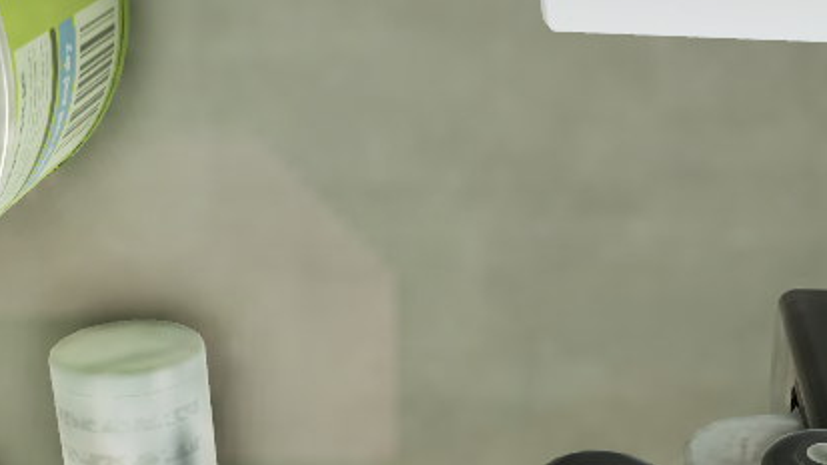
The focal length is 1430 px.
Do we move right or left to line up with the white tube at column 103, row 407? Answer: left
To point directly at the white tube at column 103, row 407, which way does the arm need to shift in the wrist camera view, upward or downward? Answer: down
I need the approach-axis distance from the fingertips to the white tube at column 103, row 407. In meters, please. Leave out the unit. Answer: 0.075
